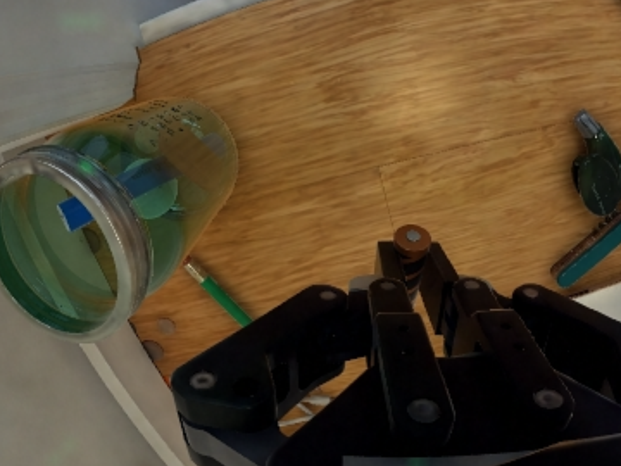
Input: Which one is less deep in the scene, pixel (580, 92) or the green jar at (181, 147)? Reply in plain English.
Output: Between pixel (580, 92) and the green jar at (181, 147), the one that comes first in depth is the green jar at (181, 147).
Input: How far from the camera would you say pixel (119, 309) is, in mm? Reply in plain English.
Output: Looking through the camera, pixel (119, 309) is about 158 millimeters away.
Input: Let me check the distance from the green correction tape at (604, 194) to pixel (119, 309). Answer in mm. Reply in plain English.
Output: The Euclidean distance from the green correction tape at (604, 194) to pixel (119, 309) measures 327 millimeters.
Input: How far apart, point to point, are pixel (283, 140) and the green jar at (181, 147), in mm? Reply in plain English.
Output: Measured in 3D, the distance from pixel (283, 140) to the green jar at (181, 147) is 101 millimeters.
